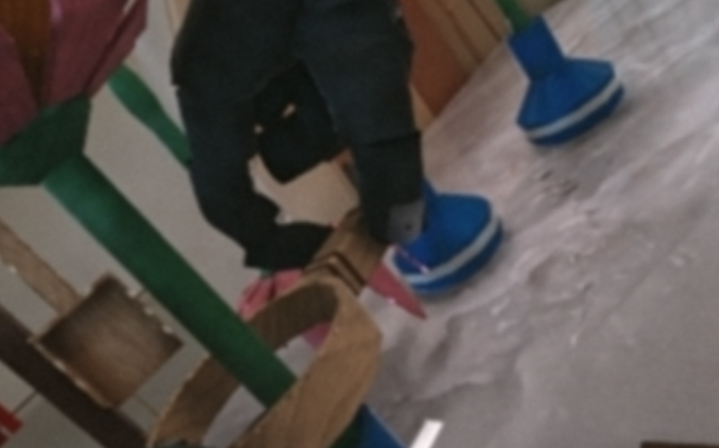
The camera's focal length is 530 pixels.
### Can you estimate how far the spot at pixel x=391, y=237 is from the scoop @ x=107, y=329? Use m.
0.207

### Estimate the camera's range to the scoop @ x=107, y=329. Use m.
0.298

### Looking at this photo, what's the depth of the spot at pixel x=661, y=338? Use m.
0.245

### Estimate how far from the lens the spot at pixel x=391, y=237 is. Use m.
0.181

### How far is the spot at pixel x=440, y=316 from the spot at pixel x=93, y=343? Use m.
0.225

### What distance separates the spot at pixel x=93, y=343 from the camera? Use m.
0.295

